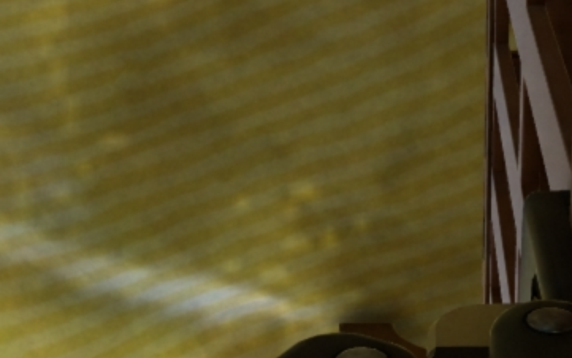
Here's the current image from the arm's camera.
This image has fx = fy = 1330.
Depth comparison of point (262, 124) and point (512, 162): the farther is point (262, 124).
From the viewpoint, point (297, 192) is farther than point (510, 87) by approximately 12.6cm.
Along the camera's viewing axis, point (377, 220) is 42.8cm out.
The camera is separated from point (202, 2) by 41.2cm.
Measured point to point, point (297, 192) and point (510, 87) are 13.7cm apart.
